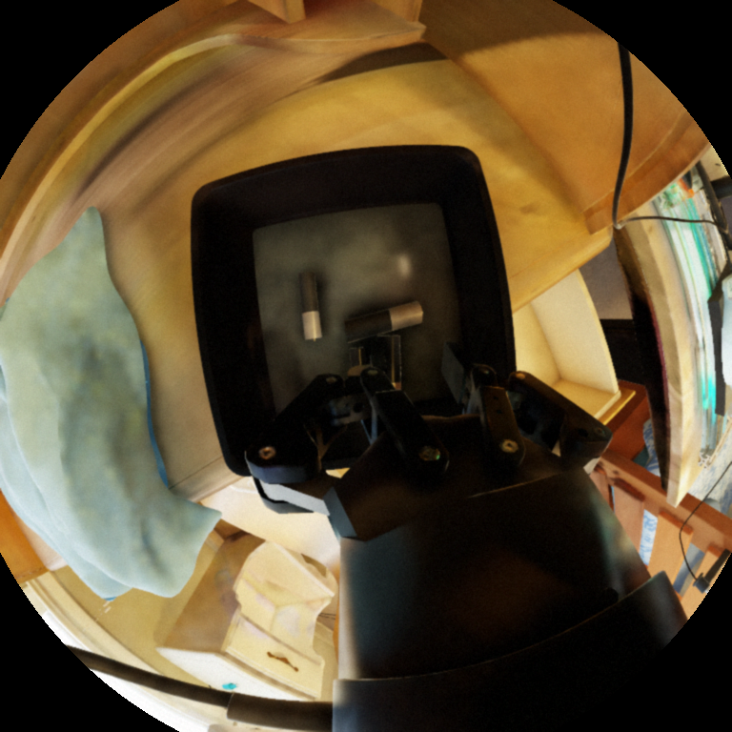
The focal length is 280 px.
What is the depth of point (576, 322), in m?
0.27
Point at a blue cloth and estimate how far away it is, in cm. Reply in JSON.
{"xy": [105, 463], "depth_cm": 10.2}
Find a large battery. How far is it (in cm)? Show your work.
Pixel: (394, 322)
Edges: (345, 332), (422, 310)
Apparent size = √((422 - 345)² + (332 - 310)²) = 80 px
Actual size ≈ 4.8 cm
Distance from the camera = focal length · actual size / apparent size = 280 · 4.8 / 80 = 16.8 cm
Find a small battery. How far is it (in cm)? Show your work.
Pixel: (313, 330)
Edges: (305, 271), (313, 340)
Apparent size = √((313 - 305)² + (340 - 271)²) = 69 px
Actual size ≈ 4.4 cm
Distance from the camera = focal length · actual size / apparent size = 280 · 4.4 / 69 = 17.9 cm
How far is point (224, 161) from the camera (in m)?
0.17
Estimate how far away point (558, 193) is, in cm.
17.4
